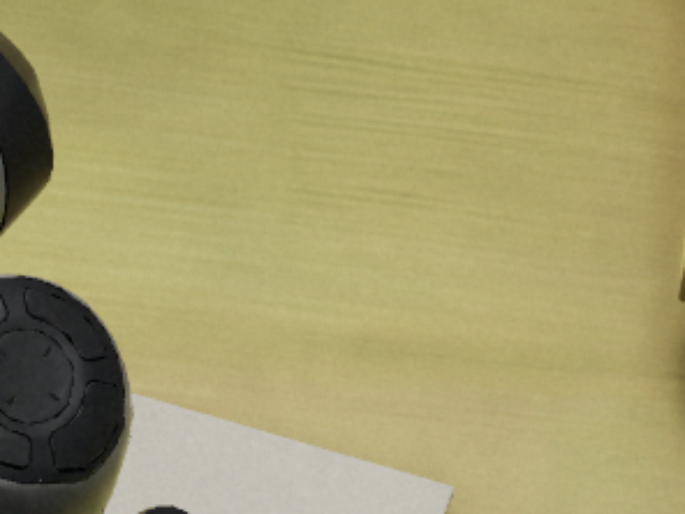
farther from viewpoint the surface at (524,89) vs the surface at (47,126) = The surface at (524,89).
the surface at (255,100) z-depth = 240 cm.
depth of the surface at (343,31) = 241 cm.
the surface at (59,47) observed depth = 240 cm.
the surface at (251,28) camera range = 241 cm.
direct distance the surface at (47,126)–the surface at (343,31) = 48 cm.
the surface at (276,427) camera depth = 232 cm.
